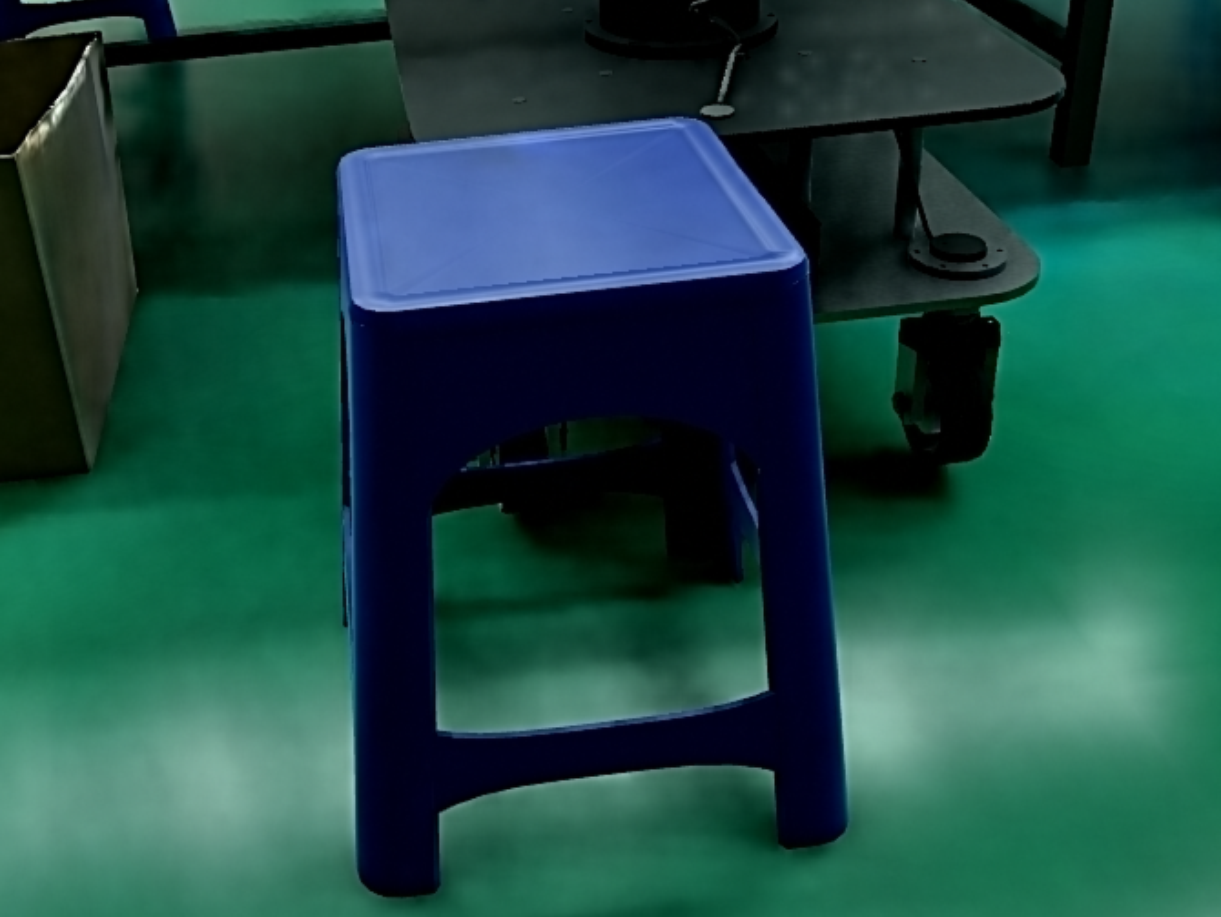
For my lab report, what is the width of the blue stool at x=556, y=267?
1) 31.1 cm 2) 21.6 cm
1)
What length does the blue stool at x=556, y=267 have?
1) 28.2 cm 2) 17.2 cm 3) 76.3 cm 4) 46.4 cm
4)
